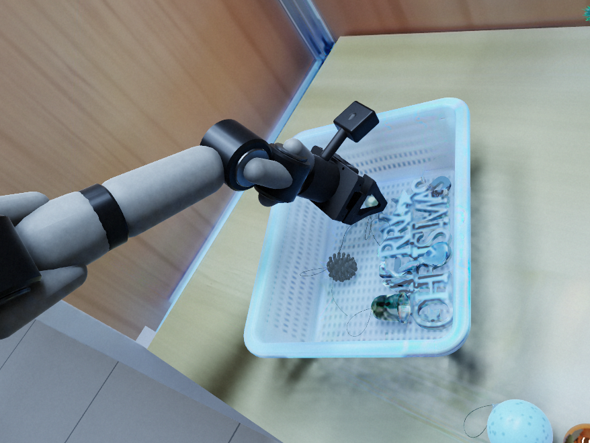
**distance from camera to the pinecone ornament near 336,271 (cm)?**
approximately 75.1cm

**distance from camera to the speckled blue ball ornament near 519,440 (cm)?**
approximately 51.9cm

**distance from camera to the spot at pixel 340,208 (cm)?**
approximately 69.9cm

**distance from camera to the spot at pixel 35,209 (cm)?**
approximately 48.9cm

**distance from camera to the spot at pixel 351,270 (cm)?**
approximately 74.3cm

